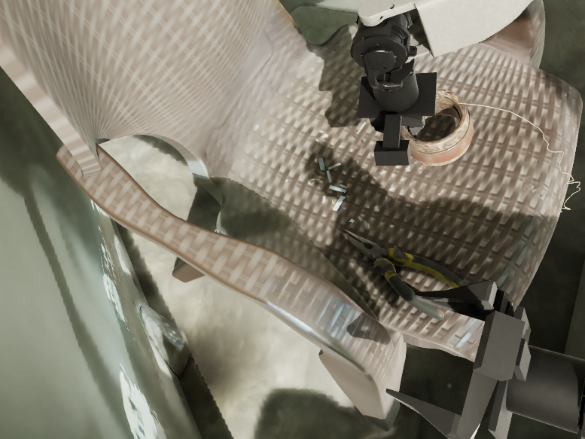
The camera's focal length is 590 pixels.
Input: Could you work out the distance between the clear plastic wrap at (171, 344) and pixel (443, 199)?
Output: About 55.6 cm, straight-line.
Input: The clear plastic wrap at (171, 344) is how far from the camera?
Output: It's roughly 109.3 cm from the lens.
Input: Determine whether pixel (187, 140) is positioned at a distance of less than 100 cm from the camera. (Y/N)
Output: Y.
